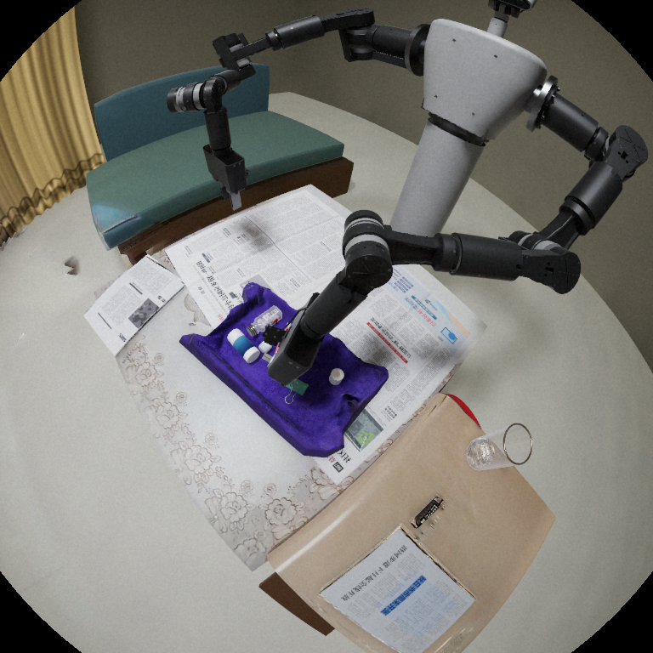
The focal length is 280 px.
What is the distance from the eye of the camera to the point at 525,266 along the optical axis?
0.333 metres

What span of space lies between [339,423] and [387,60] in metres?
0.959

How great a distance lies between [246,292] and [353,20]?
86.5 cm

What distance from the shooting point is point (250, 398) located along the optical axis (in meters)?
0.530

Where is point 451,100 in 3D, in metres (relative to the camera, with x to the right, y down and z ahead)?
(0.300, -0.541, 0.473)

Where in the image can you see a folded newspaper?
(119, 319)

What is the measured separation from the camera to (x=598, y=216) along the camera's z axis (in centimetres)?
31.2

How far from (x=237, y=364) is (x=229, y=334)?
0.067m

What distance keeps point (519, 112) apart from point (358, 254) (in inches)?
25.26

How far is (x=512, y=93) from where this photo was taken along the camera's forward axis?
1.210ft

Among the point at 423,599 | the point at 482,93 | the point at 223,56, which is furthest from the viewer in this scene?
the point at 223,56

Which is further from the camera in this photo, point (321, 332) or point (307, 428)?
point (307, 428)

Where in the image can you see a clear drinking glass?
(512, 451)

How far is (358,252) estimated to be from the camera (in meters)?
0.307

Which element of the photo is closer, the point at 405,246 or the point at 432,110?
the point at 405,246

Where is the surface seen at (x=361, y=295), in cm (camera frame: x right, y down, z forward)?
(4.5, -3.9, 35.2)

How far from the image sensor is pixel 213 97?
14.80 inches

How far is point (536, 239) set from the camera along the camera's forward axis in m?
0.380

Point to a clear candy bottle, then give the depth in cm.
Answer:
[268, 315], 63.1 cm

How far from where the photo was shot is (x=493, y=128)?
477mm
